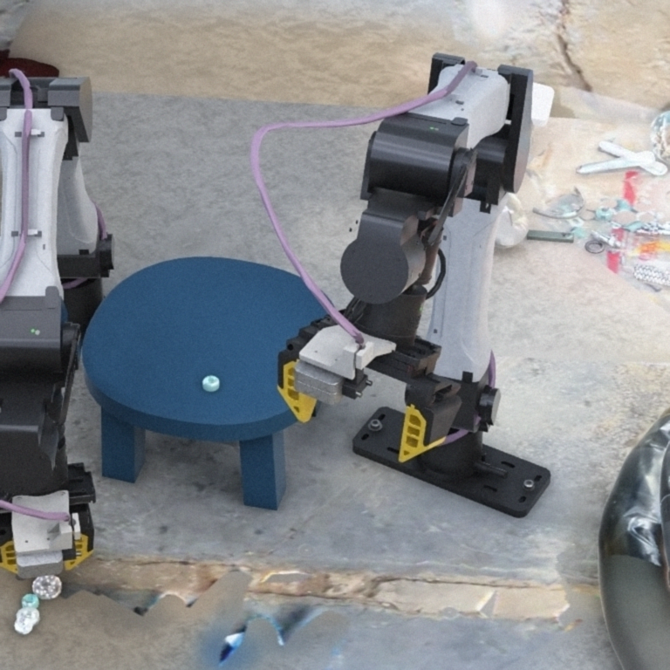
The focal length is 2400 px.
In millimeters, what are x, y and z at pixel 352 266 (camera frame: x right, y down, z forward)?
(14, -55, 1912)

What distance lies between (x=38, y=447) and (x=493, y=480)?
0.519m

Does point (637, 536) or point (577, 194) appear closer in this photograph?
point (637, 536)

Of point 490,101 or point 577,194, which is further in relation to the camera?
point 577,194

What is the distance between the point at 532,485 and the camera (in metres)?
2.396

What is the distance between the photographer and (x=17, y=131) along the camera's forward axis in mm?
2193

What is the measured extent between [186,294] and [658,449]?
0.499 m

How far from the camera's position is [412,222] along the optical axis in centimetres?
192.6

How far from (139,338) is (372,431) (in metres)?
0.267

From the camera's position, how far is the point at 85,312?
101.26 inches

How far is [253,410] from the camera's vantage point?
2.293m

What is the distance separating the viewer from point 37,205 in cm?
217.7

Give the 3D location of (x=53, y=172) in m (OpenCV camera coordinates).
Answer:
(-0.257, -0.149, 2.192)

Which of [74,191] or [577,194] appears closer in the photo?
[74,191]

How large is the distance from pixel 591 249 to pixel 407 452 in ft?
2.435

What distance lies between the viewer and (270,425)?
2.303 metres

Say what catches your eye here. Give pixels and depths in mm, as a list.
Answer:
- dark rectangular bar (547,235): 2722 mm

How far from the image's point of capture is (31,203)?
217.6 cm
